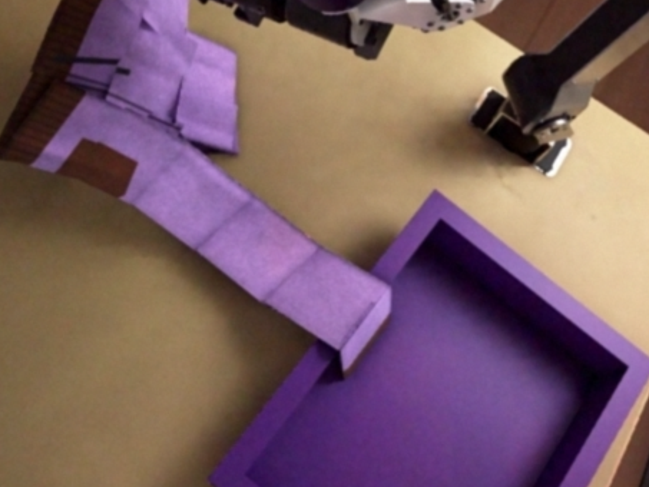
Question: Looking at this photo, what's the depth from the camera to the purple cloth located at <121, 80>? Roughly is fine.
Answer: About 0.70 metres.

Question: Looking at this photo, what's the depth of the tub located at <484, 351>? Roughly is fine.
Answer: About 0.87 metres.

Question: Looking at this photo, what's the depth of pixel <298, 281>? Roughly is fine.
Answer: About 0.80 metres.

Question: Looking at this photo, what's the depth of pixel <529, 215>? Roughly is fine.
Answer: About 0.92 metres.

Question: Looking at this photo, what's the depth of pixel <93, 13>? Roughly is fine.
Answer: About 0.65 metres.

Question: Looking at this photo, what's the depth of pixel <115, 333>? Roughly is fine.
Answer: About 0.81 metres.

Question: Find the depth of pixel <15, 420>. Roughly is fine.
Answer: I'd estimate 0.78 metres.

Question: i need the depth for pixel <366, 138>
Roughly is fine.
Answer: Approximately 0.92 metres.

